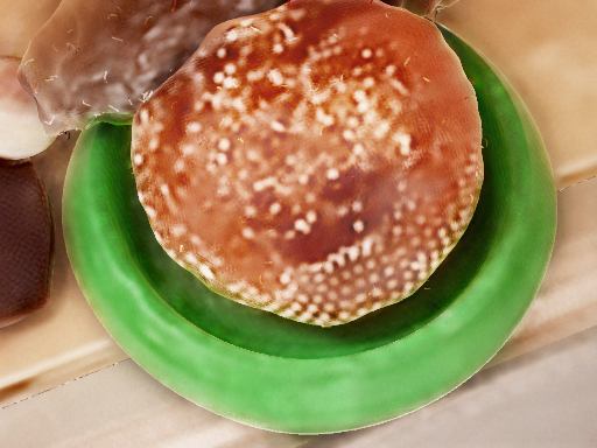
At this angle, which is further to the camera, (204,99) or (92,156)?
(92,156)

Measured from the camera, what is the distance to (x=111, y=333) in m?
0.434

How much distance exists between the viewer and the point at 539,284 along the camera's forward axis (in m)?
0.438

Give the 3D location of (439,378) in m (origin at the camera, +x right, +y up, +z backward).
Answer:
(0.036, -0.040, -0.422)

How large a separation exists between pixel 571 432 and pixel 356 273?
0.121m

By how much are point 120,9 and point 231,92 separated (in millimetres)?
47

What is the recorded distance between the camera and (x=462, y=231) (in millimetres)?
427

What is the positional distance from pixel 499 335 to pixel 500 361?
0.023 metres

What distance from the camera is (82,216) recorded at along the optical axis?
44.1 cm

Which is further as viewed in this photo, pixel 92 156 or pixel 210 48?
pixel 92 156

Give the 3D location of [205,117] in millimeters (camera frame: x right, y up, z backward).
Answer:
(-23, 26, -406)

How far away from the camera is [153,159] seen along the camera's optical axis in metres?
0.416

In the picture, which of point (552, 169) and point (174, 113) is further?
point (552, 169)

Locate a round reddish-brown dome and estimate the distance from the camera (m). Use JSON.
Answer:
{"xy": [321, 133], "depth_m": 0.399}

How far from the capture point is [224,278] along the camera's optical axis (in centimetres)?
41.1

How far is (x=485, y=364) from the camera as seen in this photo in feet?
1.476

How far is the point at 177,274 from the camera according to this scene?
44.2cm

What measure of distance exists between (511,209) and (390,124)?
0.178ft
